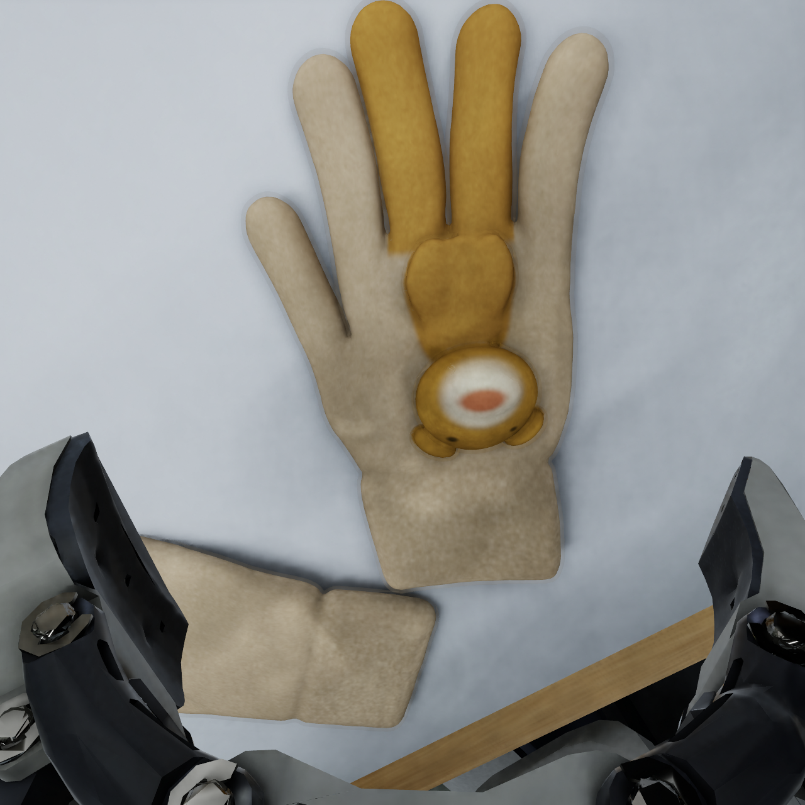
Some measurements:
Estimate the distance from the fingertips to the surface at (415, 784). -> roughly 298 millimetres
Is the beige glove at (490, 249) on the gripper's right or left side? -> right
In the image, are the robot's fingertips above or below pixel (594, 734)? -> above
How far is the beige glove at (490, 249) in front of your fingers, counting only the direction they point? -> roughly 61 millimetres
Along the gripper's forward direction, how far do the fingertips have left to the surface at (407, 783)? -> roughly 14 millimetres
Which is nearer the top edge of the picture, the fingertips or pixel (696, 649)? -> the fingertips
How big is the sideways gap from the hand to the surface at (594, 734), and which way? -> 112 millimetres to the right
